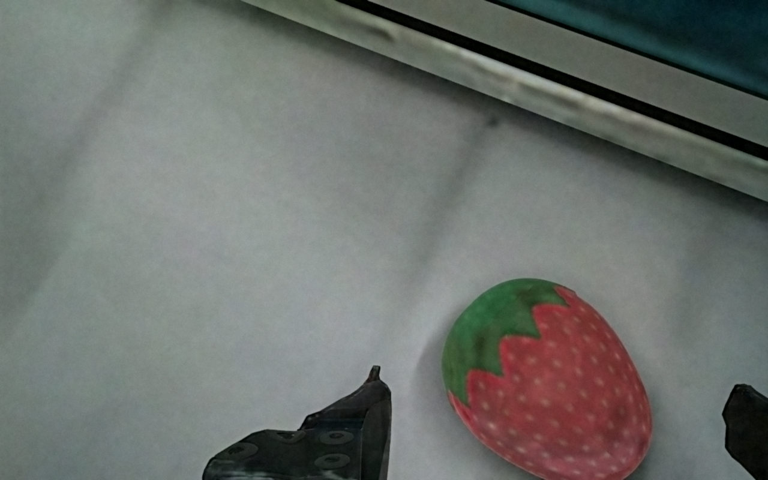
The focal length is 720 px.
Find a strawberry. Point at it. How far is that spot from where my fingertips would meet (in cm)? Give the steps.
Where the fingertips would meet: at (546, 393), depth ≈ 19.1 cm
Strawberry: at (540, 362), depth ≈ 18.1 cm
Ahead = object depth − fingertip depth = 18.1 − 19.1 = -1.0 cm
Right of the fingertips ≈ -0.4 cm
Down from the fingertips ≈ -1.0 cm
Total distance = √(ahead² + right² + down²) = √((-1.0)² + (-0.4)² + (-1.0)²) = 1.5 cm
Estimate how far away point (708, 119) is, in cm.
19.8
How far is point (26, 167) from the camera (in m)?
0.257
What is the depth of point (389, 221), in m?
0.242
